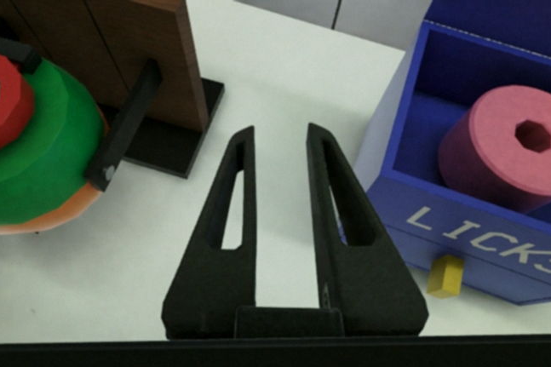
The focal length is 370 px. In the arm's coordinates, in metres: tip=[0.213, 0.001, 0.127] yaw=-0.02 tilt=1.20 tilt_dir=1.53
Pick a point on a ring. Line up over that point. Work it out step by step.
Ring: at (2, 129)
Where the gripper would land: (263, 261)
Gap right in the picture ~ -0.140 m
Gap up in the picture ~ 0.041 m
Picture right, in the arm's axes = (cos(yaw), sin(yaw)) = (cos(-0.02), sin(-0.02)) = (1.000, -0.020)
Picture up, in the arm's axes = (-sin(yaw), cos(yaw)) = (0.020, 1.000)
Move = gap right * picture right + gap up * picture up = -0.140 * (1.000, -0.020) + 0.041 * (0.020, 1.000) = (-0.139, 0.044) m
New position = tip + move = (0.213, 0.001) + (-0.139, 0.044) = (0.074, 0.045) m
Distance to move = sqrt((-0.139)**2 + 0.044**2) = 0.146 m
Lined up already (within 0.02 m)? 0.146 >= 0.02, so no
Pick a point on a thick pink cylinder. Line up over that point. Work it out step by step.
Thick pink cylinder: at (530, 170)
Where the gripper would land: (263, 261)
Gap right in the picture ~ 0.150 m
Gap up in the picture ~ 0.025 m
Picture right, in the arm's axes = (cos(yaw), sin(yaw)) = (cos(-0.02), sin(-0.02)) = (1.000, -0.020)
Picture up, in the arm's axes = (-sin(yaw), cos(yaw)) = (0.020, 1.000)
Move = gap right * picture right + gap up * picture up = 0.150 * (1.000, -0.020) + 0.025 * (0.020, 1.000) = (0.150, 0.022) m
New position = tip + move = (0.213, 0.001) + (0.150, 0.022) = (0.363, 0.023) m
Distance to move = sqrt(0.150**2 + 0.022**2) = 0.152 m
Lined up already (within 0.02 m)? 0.152 >= 0.02, so no
